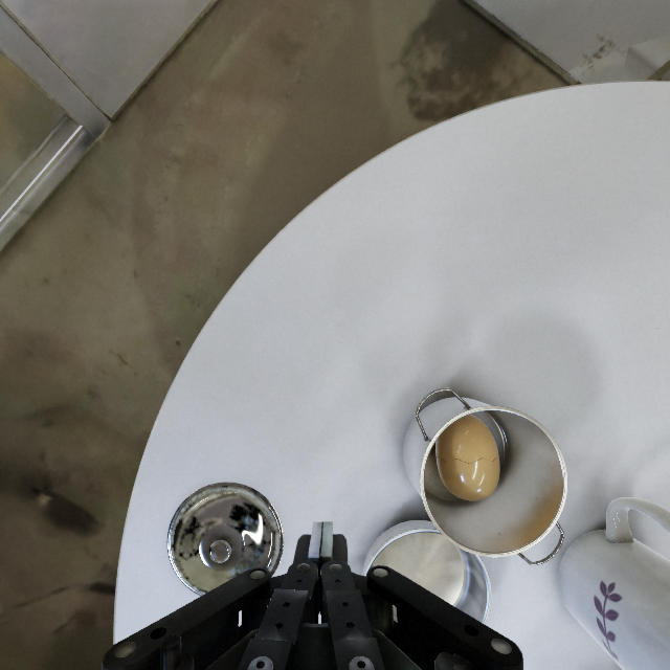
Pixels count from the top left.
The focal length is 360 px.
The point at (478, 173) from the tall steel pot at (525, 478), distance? approximately 0.251 m
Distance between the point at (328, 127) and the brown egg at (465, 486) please approximately 1.091 m
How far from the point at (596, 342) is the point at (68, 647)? approximately 1.450 m
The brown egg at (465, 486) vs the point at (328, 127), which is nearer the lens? the brown egg at (465, 486)
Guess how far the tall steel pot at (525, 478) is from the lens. approximately 0.271 m
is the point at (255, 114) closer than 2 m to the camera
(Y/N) Y
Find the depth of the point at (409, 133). approximately 1.068 m
